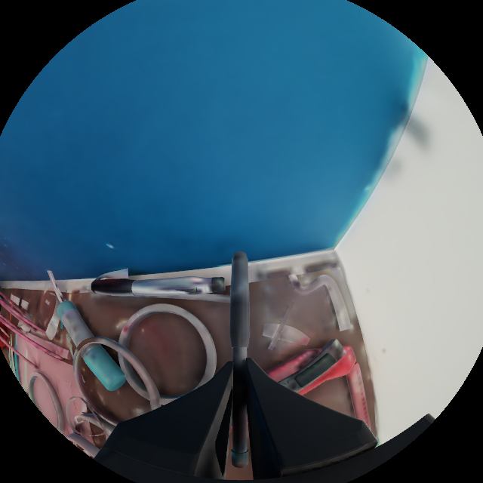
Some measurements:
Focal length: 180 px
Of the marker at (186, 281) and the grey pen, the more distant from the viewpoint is the marker.
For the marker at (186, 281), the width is 1.6 cm.
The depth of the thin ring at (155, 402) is 8.7 cm.
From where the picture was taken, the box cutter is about 10.5 cm away.
